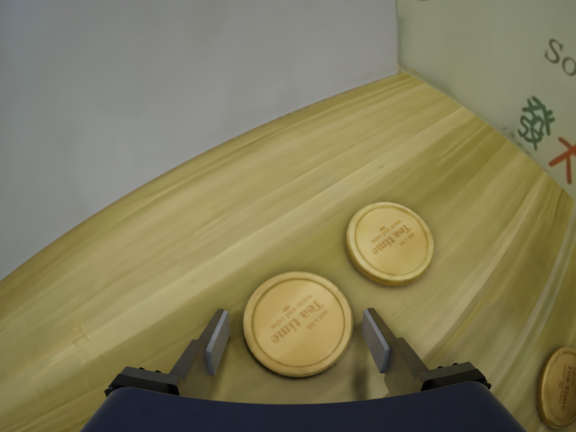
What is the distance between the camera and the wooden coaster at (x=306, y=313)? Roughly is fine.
19 cm
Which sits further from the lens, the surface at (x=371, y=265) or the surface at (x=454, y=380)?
the surface at (x=371, y=265)
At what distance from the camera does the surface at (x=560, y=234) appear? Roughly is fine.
23 cm
